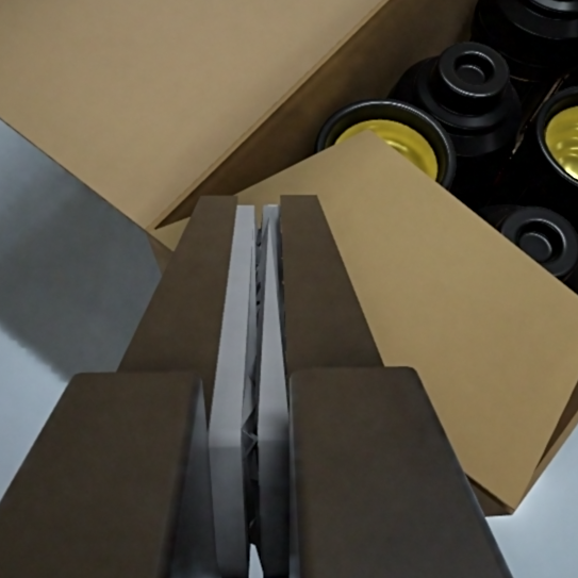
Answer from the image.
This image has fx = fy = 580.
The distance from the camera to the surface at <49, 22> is 12.4 centimeters.
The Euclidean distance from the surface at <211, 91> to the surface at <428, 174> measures 5.8 centimeters.
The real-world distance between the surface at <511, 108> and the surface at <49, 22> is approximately 11.4 centimeters.
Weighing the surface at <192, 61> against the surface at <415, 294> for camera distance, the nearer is the surface at <415, 294>.
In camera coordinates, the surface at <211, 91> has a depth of 12.0 centimeters.
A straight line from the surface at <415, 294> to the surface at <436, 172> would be 5.6 centimeters long.
